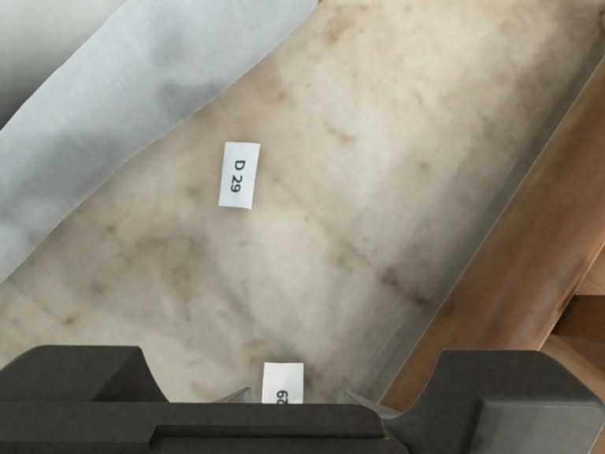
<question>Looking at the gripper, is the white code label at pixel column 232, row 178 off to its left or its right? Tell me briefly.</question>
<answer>Easy: left.</answer>
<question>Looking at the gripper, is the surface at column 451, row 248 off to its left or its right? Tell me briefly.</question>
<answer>Easy: right.</answer>
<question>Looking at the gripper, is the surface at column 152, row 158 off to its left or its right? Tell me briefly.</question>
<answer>Easy: left.</answer>
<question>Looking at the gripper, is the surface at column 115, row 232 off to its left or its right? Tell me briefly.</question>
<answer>Easy: left.</answer>
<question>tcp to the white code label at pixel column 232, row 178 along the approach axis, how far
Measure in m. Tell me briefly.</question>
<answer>Approx. 0.049 metres.</answer>
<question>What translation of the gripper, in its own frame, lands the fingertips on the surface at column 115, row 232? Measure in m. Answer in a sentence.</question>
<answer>The gripper should go 0.100 metres to the left, 0.076 metres up and 0.038 metres forward.</answer>
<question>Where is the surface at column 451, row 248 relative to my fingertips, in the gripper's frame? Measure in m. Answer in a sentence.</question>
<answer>The gripper should go 0.094 metres to the right, 0.063 metres up and 0.044 metres forward.</answer>
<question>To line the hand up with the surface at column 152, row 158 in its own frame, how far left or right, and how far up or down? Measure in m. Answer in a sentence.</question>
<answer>The gripper should go 0.081 metres to the left and 0.115 metres up.</answer>
